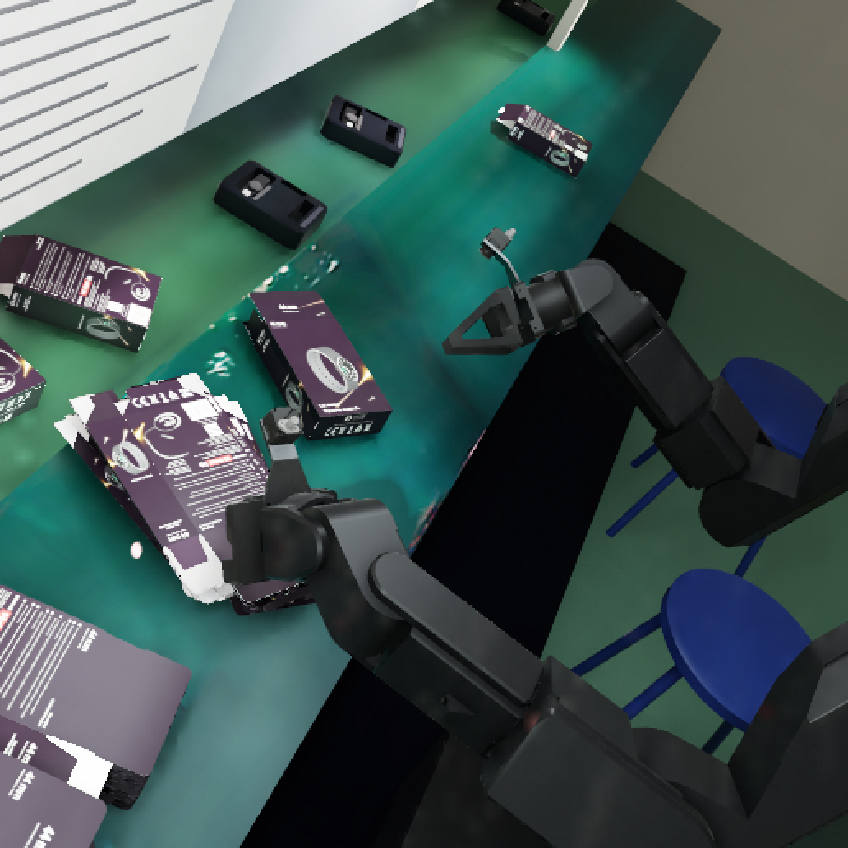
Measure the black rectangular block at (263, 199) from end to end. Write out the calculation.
Real size ≈ 14.5 cm
Edges: (227, 177), (314, 231)
Apparent size = √((314 - 227)² + (231 - 177)²) = 102 px
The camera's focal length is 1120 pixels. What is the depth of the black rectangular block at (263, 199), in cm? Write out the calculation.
Depth = focal length · real size / apparent size = 1120 · 14.5 / 102 = 159.2 cm
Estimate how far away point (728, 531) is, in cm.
132.1
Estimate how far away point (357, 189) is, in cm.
181.2
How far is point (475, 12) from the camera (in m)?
2.727
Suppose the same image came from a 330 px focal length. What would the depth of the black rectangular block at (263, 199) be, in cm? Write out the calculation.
Depth = focal length · real size / apparent size = 330 · 14.5 / 102 = 46.9 cm
